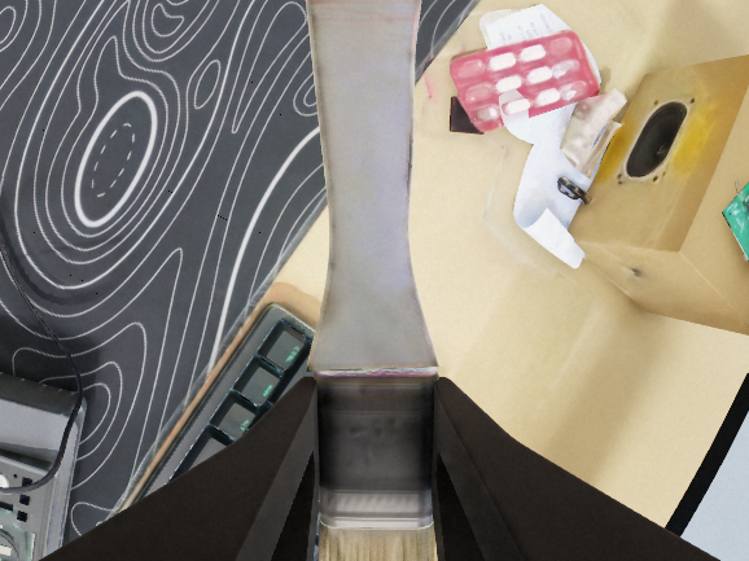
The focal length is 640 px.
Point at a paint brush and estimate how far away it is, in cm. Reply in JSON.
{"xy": [358, 56], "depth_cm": 10.6}
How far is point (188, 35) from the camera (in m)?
0.33
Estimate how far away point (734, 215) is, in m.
0.33
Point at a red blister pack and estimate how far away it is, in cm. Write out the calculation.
Pixel: (566, 61)
Opposite edges: (512, 42), (537, 115)
Size in pixels = sqrt((537 - 512)^2 + (115 - 42)^2) = 77 px
True size ≈ 5.1 cm
Depth = focal length * true size / size in pixels = 640 * 5.1 / 77 = 42.4 cm
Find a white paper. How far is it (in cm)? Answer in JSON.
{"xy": [531, 213], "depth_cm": 41.5}
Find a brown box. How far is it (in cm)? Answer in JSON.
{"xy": [692, 126], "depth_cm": 36.5}
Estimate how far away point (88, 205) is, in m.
0.32
